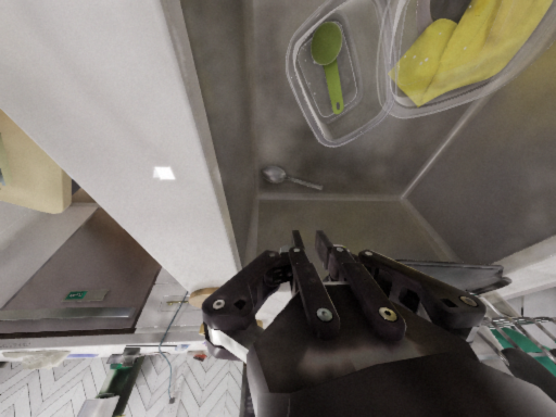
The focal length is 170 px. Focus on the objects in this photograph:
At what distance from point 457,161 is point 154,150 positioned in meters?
0.47

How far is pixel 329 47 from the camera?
8.53 inches

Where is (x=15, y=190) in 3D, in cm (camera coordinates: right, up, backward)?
(-52.9, 3.6, -33.6)

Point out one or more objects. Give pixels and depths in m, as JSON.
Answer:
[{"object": "green spoon", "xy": [326, 54], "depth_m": 0.224}, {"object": "clear food container", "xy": [367, 65], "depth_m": 0.232}, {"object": "metal spoon", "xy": [280, 175], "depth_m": 0.370}, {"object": "metal dish rack", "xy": [528, 366], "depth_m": 0.145}]

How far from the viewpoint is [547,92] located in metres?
0.22

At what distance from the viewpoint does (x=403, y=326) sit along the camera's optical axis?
6.2 centimetres

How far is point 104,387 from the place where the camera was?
930 mm

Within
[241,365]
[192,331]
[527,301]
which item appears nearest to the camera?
[527,301]

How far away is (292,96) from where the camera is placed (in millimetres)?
272

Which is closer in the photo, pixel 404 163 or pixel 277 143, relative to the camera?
pixel 277 143

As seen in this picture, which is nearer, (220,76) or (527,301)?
(220,76)

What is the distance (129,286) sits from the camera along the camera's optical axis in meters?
0.87

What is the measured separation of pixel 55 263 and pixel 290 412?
1552 millimetres

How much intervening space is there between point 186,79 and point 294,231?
0.13 metres

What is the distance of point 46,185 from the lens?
0.33 meters

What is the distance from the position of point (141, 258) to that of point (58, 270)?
1.323 ft

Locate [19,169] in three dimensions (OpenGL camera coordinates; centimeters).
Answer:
(-47.3, 7.0, -30.3)

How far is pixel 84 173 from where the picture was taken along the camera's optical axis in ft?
0.32
